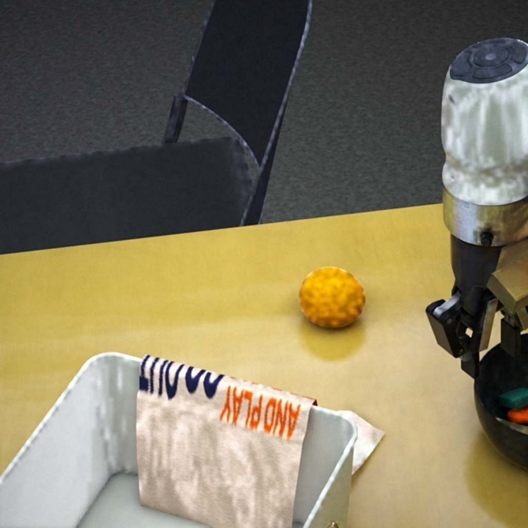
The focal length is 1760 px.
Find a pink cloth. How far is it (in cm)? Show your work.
Position in the image: (229, 435)
Edge pixels: (136, 429), (298, 472)
Span in the image = √((298 − 136)² + (472 − 429)²) = 168 px
True span ≈ 17.4 cm
Distance from the camera = focal length × true span / span in the image = 1760 × 17.4 / 168 = 182.3 cm
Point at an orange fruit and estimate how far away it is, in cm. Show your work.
Position in the image: (330, 287)
Edge pixels: (308, 274), (354, 320)
Span in the image = √((354 − 308)² + (320 − 274)²) = 65 px
True span ≈ 7.4 cm
Distance from the camera = focal length × true span / span in the image = 1760 × 7.4 / 65 = 200.4 cm
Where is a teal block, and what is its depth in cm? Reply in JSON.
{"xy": [505, 400], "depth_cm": 188.9}
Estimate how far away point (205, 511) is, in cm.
177.8
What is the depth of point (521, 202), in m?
1.576
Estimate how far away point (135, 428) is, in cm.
180.5
